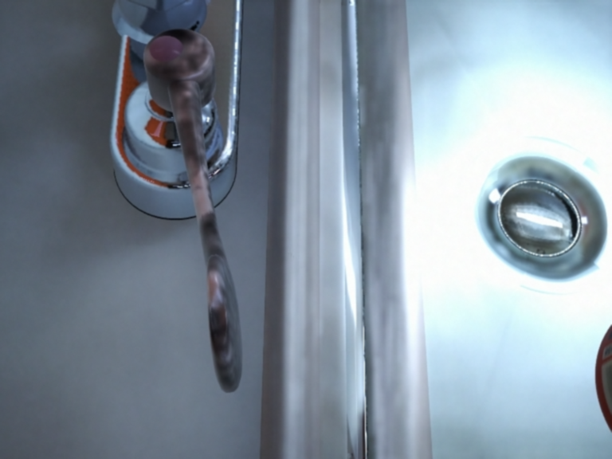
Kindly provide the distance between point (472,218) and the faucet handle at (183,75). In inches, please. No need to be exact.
9 inches.
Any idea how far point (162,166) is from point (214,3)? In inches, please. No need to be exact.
3 inches.
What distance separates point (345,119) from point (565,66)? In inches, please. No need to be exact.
9 inches.
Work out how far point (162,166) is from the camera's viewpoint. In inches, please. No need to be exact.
10 inches.
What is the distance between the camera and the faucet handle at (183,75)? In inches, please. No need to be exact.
8 inches.
